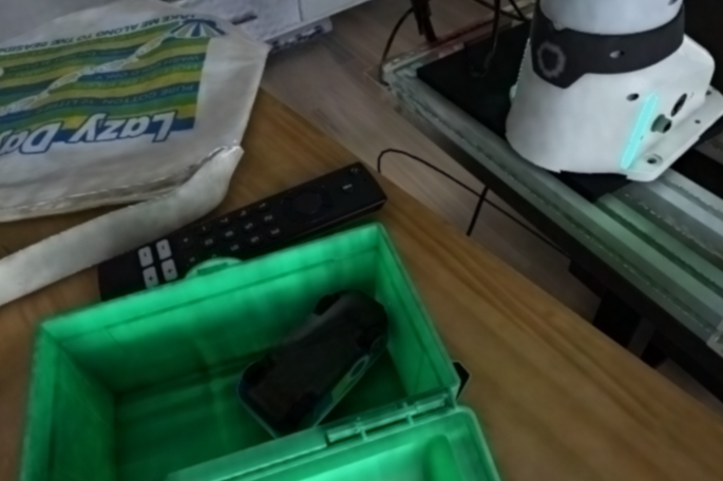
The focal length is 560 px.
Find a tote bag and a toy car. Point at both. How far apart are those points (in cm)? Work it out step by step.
Tote bag: pixel (119, 91), depth ~ 43.6 cm
Toy car: pixel (292, 406), depth ~ 20.7 cm
Difference across the image ~ 22.2 cm
Depth difference = 43.6 - 20.7 = 22.9 cm
Distance = sqrt(difference across the image**2 + depth difference**2) = sqrt(22.2**2 + 22.9**2) = 31.9 cm
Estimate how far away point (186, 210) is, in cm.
31.8
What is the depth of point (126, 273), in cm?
28.9
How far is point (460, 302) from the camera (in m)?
0.263
